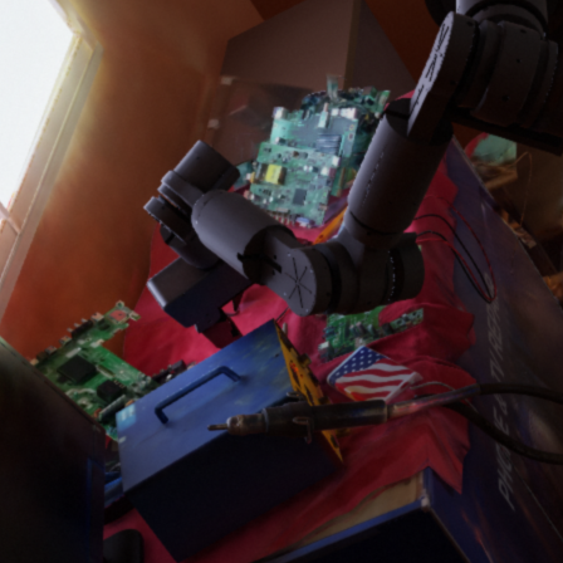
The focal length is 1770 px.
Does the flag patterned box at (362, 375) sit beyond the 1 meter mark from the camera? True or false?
True.
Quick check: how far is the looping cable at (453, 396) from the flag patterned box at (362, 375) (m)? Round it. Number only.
0.2
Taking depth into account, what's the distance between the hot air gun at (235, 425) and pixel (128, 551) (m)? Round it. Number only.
0.3
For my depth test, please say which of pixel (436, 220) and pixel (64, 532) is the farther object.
pixel (436, 220)
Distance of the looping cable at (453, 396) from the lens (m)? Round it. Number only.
2.2
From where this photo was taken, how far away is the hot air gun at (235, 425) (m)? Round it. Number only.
2.1
